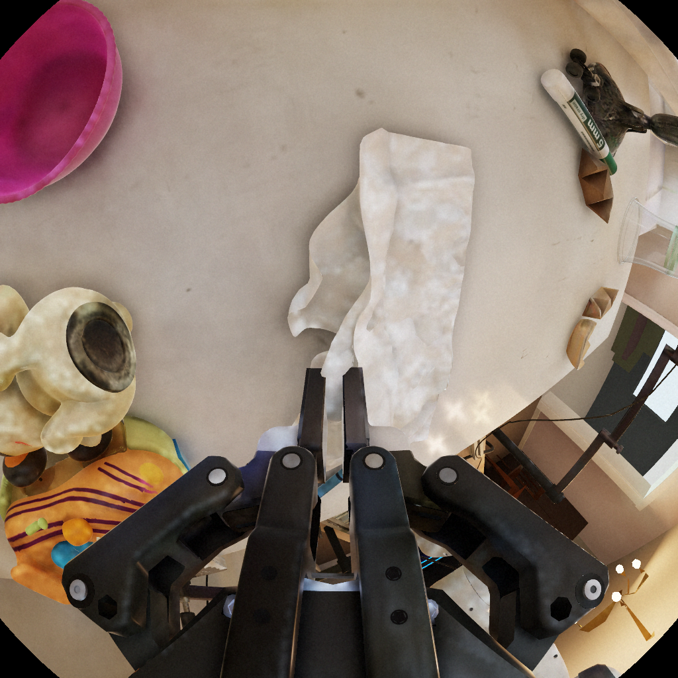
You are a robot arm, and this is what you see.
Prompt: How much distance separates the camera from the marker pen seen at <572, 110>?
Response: 113 millimeters

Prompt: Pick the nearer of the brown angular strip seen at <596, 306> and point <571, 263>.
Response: Point <571, 263>

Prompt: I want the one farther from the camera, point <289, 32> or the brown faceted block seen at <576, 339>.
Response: The brown faceted block seen at <576, 339>

